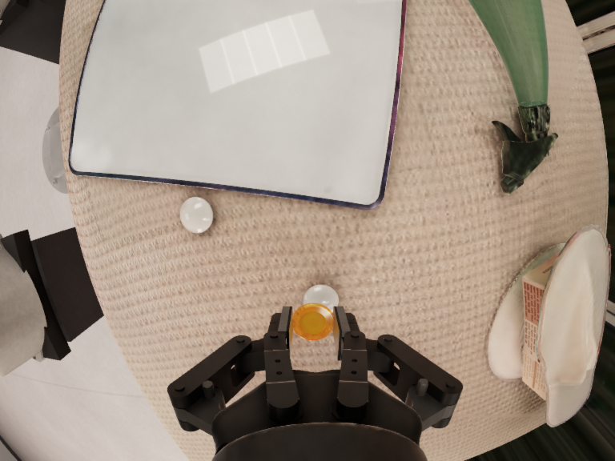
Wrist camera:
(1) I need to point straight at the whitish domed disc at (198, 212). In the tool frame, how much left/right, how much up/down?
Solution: left: 0.088 metres, up: 0.073 metres
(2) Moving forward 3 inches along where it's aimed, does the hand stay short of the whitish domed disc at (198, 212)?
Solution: no
